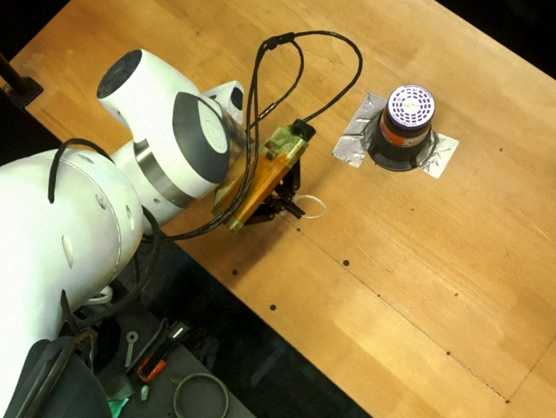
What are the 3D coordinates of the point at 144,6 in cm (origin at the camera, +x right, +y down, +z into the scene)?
(-23.8, -36.1, 120.2)

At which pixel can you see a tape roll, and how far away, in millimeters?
(228,406), 1015 millimeters

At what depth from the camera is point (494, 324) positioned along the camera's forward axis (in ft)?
3.391

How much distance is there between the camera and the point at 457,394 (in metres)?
1.009

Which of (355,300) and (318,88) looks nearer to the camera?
(355,300)

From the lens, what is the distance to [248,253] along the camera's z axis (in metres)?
1.076

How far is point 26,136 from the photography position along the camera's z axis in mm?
1449

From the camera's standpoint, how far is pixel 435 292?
104.9 cm

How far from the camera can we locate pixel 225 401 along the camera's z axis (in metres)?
1.035

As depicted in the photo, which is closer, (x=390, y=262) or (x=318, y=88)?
(x=390, y=262)

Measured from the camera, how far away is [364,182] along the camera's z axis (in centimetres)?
109.9

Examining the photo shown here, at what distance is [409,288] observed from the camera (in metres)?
1.052

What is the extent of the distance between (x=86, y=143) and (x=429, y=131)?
669mm

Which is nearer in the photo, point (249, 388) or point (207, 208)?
point (207, 208)

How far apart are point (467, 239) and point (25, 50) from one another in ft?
2.685

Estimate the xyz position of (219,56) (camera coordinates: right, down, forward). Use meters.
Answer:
(-0.101, -0.262, 1.169)

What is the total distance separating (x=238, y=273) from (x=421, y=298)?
279mm

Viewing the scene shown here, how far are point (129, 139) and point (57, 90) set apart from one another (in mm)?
164
